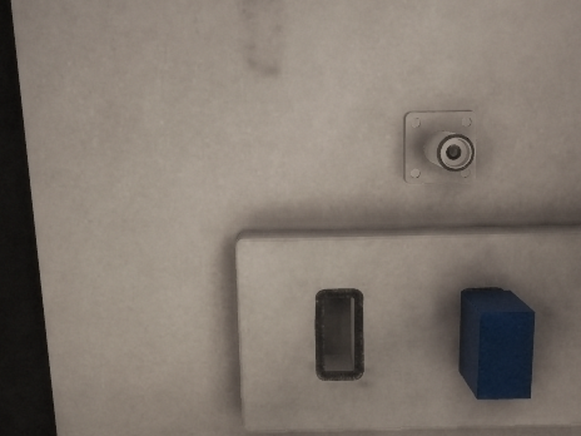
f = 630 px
viewer distance to the point at (30, 410)	17.6 centimetres
lens-to-point at (58, 397) distance	16.9 centimetres
distance from camera to the point at (498, 46)	15.1 centimetres
